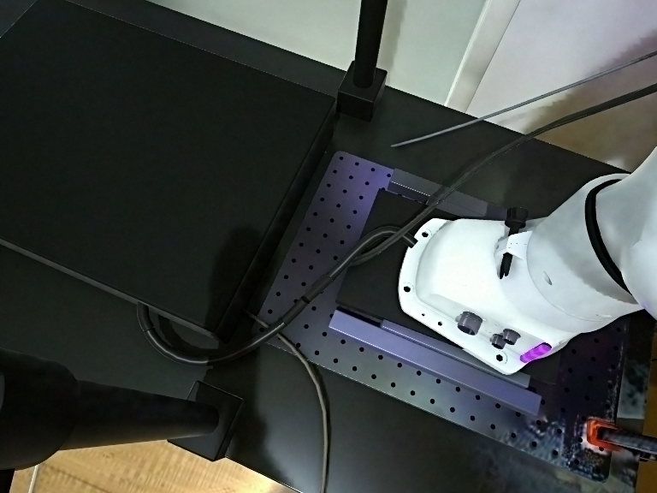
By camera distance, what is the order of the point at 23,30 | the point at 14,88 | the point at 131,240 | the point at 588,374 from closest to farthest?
the point at 131,240
the point at 588,374
the point at 14,88
the point at 23,30

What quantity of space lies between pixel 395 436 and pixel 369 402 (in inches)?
1.93

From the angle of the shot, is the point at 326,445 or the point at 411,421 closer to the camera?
the point at 326,445

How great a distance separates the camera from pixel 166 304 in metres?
0.48

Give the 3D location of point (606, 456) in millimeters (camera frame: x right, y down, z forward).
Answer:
(329, 249, 508)

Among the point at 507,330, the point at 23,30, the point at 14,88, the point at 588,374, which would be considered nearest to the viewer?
the point at 507,330

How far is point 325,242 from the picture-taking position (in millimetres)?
596

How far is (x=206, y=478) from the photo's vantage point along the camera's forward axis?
3.914 feet

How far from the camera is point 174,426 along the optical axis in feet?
1.07

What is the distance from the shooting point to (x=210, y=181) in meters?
0.54

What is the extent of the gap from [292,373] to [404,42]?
87.8cm

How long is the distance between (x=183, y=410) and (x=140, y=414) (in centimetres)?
9.5

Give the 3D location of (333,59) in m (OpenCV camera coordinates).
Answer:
(0.013, -0.520, 1.196)

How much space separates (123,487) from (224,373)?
3.019 feet

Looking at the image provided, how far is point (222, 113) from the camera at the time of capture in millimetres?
577

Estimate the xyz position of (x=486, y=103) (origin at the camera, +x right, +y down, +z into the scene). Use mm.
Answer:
(348, -314, 946)

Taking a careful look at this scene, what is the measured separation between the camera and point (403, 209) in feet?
1.91

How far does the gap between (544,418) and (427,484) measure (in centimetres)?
16.4

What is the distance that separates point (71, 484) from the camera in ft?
3.86

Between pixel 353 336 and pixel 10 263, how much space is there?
473mm

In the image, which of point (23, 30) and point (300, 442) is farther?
point (23, 30)

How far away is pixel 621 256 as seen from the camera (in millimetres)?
232
